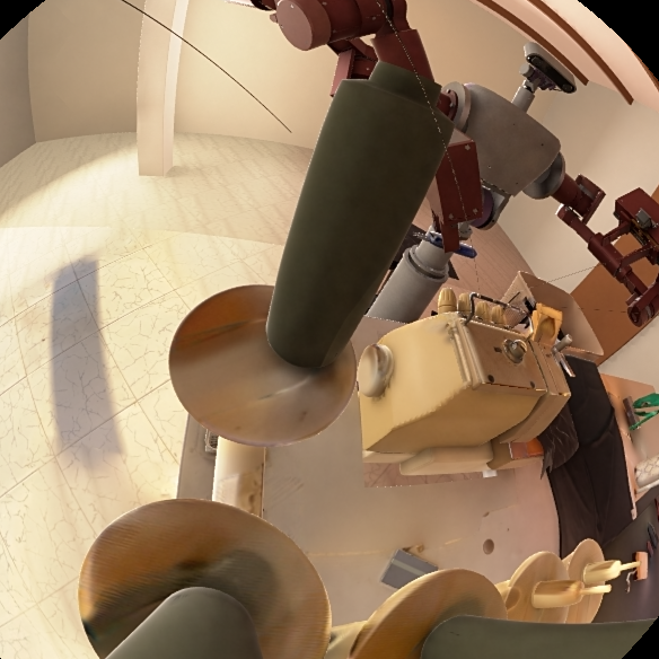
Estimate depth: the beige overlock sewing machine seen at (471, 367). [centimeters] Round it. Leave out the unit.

28

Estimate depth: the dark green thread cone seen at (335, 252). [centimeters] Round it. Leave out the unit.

12

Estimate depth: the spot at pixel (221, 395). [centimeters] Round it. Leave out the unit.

17

